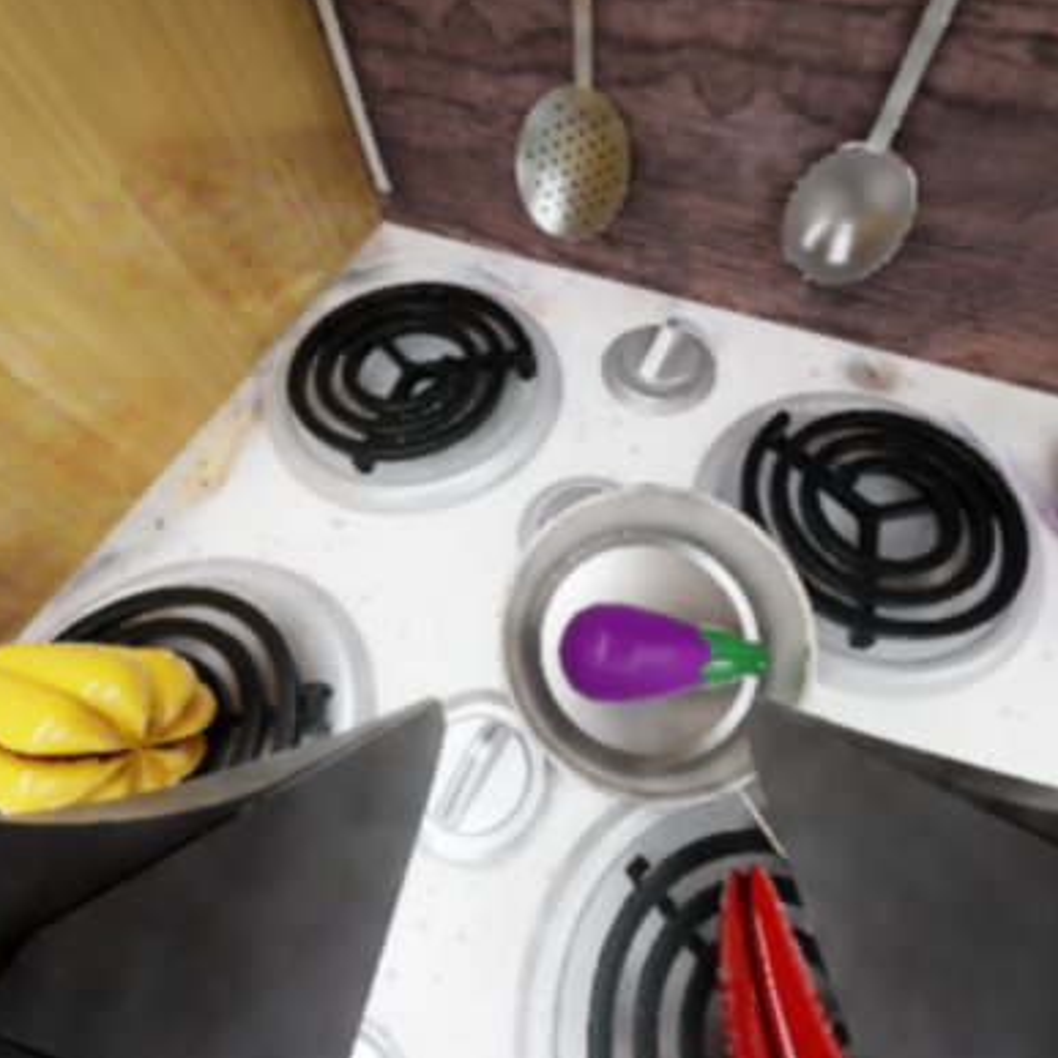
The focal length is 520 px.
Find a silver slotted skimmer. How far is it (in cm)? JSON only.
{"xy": [567, 179], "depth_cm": 23.6}
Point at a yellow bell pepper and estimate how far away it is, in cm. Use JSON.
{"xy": [110, 701], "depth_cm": 12.9}
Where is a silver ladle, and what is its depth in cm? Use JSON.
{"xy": [835, 195], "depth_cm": 20.7}
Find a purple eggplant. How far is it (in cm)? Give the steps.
Position in the image: (657, 652)
Edge pixels: (557, 653), (768, 653)
Apparent size = 768 - 557 = 211 px
True size: about 7.0 cm
Distance = focal length * true size / apparent size = 520 * 7.0 / 211 = 17.3 cm
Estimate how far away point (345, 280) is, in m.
0.286
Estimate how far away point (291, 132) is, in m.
0.235
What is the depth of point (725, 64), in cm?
18.9
